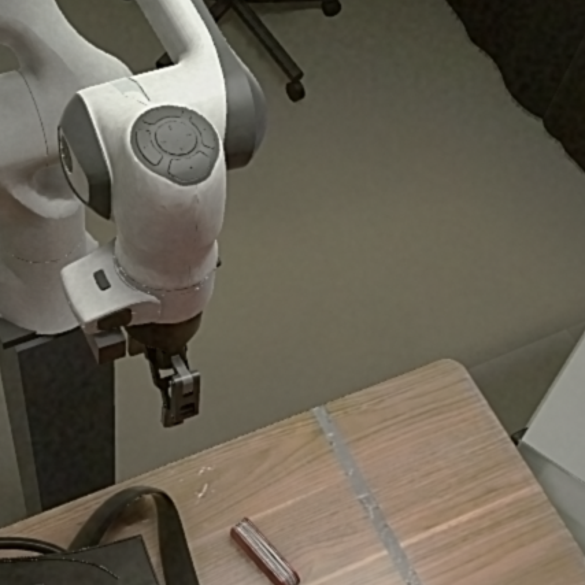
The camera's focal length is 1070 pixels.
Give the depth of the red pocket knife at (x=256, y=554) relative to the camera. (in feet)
4.2 feet
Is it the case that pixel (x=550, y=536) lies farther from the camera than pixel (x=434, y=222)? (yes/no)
no
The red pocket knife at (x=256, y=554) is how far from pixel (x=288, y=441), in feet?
0.6 feet
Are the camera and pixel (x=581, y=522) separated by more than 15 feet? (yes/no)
no
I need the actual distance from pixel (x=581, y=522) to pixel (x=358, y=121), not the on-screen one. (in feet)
4.2 feet
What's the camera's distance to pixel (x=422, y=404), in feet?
4.8 feet
